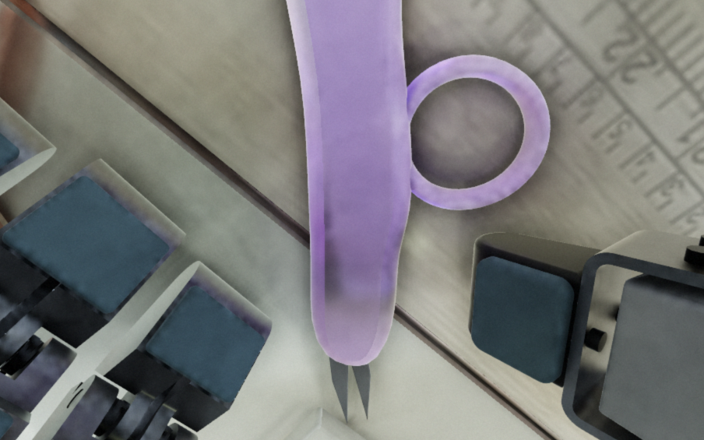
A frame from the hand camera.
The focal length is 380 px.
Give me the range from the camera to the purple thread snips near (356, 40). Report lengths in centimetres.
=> Approx. 6.9 centimetres
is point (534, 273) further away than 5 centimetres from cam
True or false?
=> True
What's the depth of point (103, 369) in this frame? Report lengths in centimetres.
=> Approx. 7.8 centimetres
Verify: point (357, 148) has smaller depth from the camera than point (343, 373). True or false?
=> True
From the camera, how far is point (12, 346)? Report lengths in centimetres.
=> Approx. 6.5 centimetres
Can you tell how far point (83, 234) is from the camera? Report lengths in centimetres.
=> Approx. 7.0 centimetres
